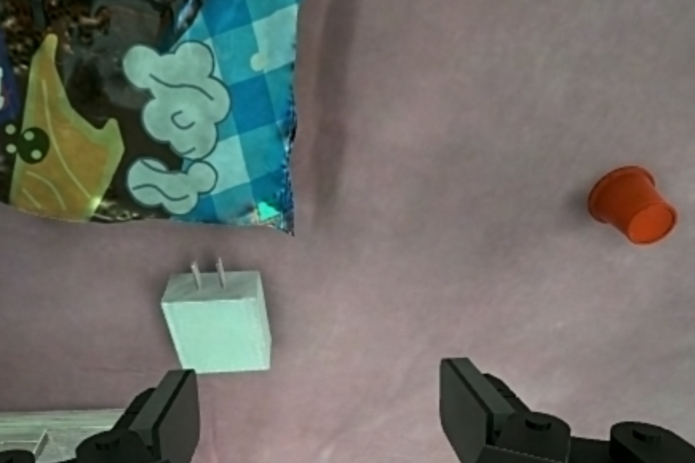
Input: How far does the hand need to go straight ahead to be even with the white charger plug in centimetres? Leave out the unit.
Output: 10.9
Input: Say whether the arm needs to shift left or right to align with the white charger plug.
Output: left
